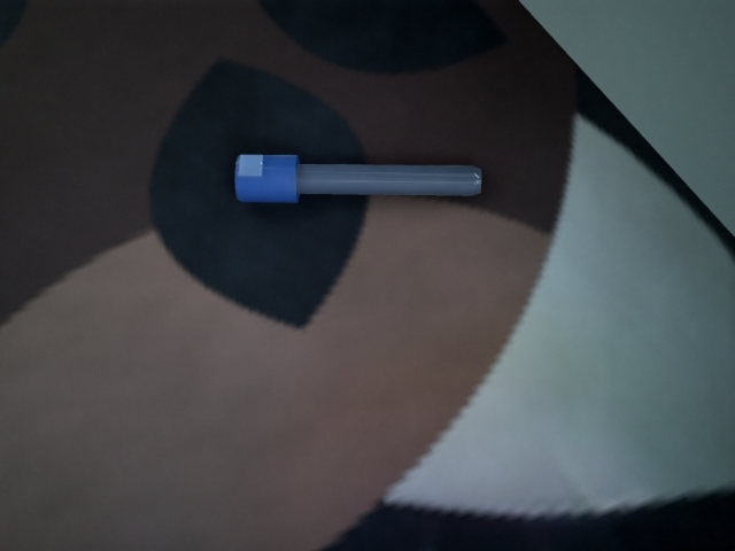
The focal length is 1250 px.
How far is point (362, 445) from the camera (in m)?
0.582
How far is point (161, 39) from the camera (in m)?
0.689
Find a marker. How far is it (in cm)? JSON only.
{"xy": [288, 175], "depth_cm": 61.9}
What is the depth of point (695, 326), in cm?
59.1
